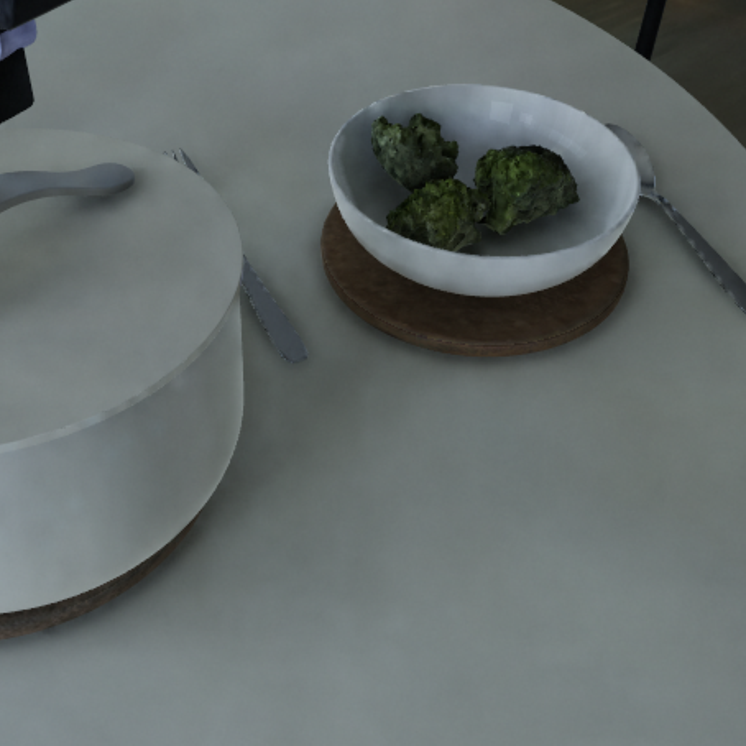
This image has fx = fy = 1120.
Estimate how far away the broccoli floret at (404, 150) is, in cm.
66.9
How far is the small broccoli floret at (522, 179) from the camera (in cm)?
66.6
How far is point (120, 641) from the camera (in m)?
0.457
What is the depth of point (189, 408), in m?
0.428
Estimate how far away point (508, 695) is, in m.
0.452
